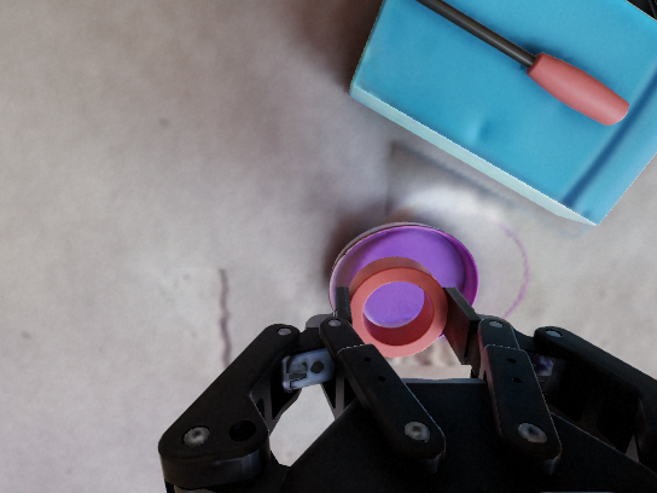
> Camera-wise, the surface at (52, 485) or the red tape roll at (411, 271), which is closer?
Between the surface at (52, 485) and the red tape roll at (411, 271), the lens is nearest to the red tape roll at (411, 271).
> Camera-wise, the surface at (378, 430) or the surface at (510, 309), which is closer?
Between the surface at (378, 430) and the surface at (510, 309), the lens is nearest to the surface at (378, 430).
> Camera-wise, the surface at (586, 332) or the surface at (429, 450), which is closer?
Between the surface at (586, 332) and the surface at (429, 450), the lens is nearest to the surface at (429, 450).
> Camera-wise, the surface at (65, 68) or the surface at (494, 353), which is closer?
Between the surface at (65, 68) and the surface at (494, 353), the lens is nearest to the surface at (494, 353).
> distance from the surface at (586, 332) to the red tape roll at (411, 271)?
The straight-line distance between the surface at (586, 332) and the red tape roll at (411, 271) is 18.3 cm.
